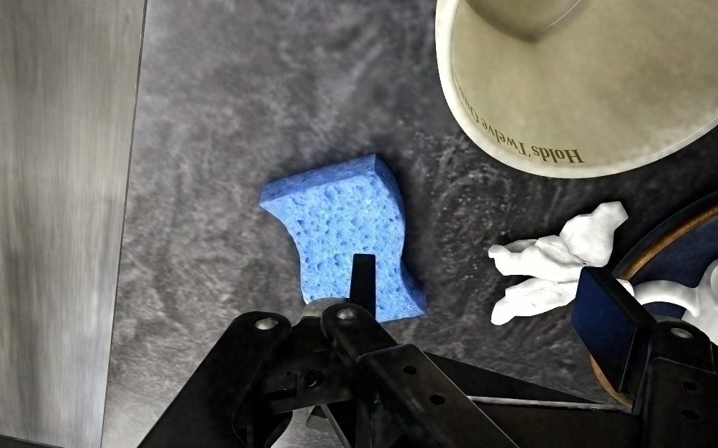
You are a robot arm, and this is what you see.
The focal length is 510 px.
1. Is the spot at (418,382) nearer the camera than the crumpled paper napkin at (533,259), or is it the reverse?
the spot at (418,382)
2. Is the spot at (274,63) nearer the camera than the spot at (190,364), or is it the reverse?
the spot at (274,63)
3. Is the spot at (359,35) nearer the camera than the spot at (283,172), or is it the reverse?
the spot at (359,35)
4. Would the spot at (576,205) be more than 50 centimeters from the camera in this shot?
no
